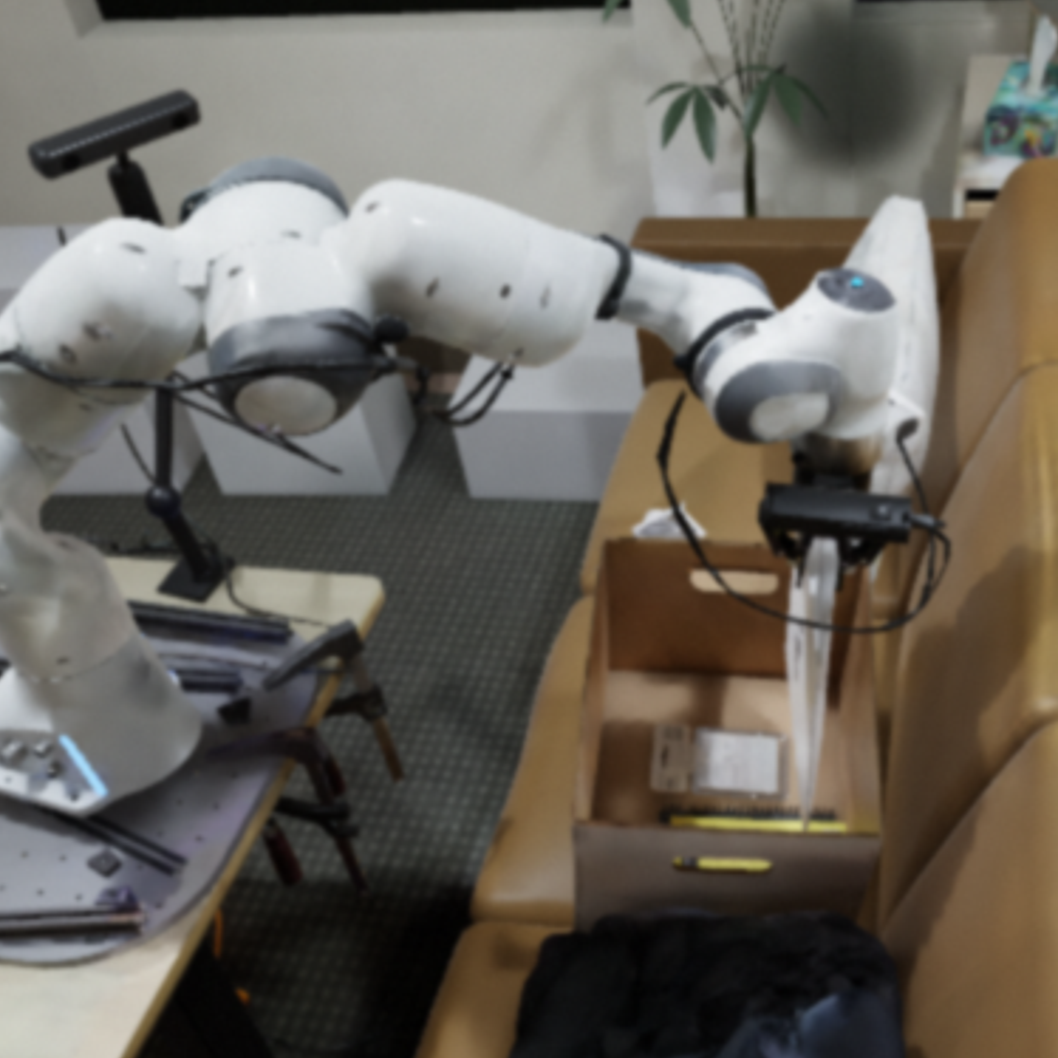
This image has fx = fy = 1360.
Need depth of the blister pack near [756, 751] from the camera.
About 5.6 feet
Need the blister pack near [756, 751]'s length.
About 0.5 feet
What's the depth of the potted plant near [700, 114] in this frame?
About 8.2 feet
How far is the white sign near [813, 686] from me, looking through this camera?
About 4.2 feet
